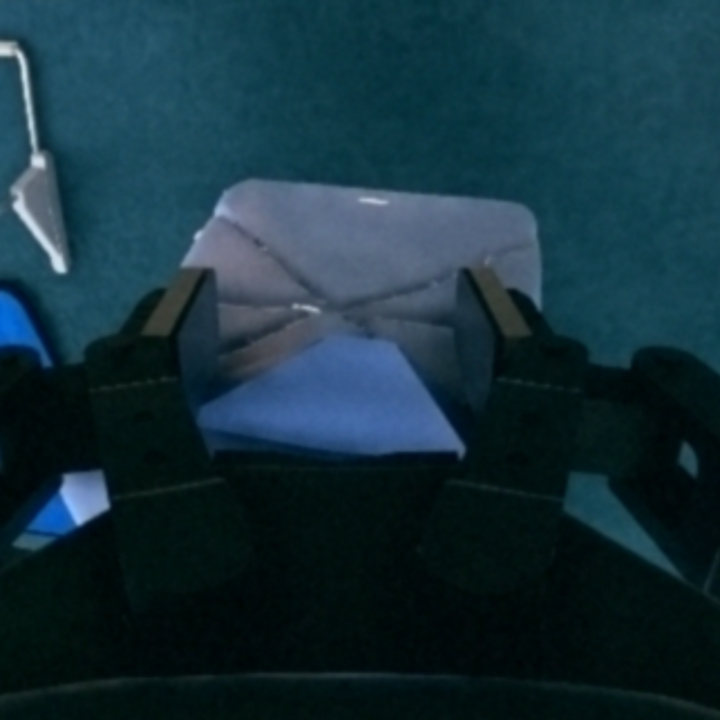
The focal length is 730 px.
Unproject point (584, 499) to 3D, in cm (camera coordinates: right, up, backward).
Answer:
(14.7, -9.6, -46.7)

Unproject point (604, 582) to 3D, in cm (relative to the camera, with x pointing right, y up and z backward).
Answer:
(2.5, -2.3, -7.0)

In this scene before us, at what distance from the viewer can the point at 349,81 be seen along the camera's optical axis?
1.047 ft

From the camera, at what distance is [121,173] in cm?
37.6

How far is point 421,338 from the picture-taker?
0.163 meters

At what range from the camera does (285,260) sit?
0.186 meters

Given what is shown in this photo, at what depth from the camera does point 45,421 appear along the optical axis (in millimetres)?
108

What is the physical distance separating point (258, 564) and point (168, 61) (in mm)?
317

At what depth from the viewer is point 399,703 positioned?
0.029m

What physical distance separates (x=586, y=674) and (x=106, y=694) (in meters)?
0.045

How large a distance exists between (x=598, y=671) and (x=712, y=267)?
1.088 ft

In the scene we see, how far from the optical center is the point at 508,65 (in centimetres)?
30.0

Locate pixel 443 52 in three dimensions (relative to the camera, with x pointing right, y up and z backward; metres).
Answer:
(0.038, 0.135, -0.302)

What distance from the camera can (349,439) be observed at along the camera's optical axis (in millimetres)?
136

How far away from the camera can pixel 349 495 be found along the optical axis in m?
0.084
